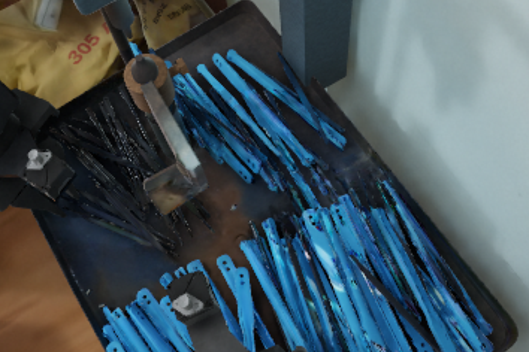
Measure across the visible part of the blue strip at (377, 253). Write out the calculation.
Real size ≈ 11.5 cm
Edge pixels: (344, 195), (417, 322)
Size in pixels = √((417 - 344)² + (322 - 195)²) = 146 px
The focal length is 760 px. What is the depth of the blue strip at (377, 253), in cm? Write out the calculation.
Distance from the camera = focal length × real size / size in pixels = 760 × 11.5 / 146 = 59.9 cm
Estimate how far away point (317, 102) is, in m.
0.708
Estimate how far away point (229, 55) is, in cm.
72.7
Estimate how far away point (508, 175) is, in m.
0.543
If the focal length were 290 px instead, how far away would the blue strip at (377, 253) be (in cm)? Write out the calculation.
Distance from the camera = focal length × real size / size in pixels = 290 × 11.5 / 146 = 22.8 cm
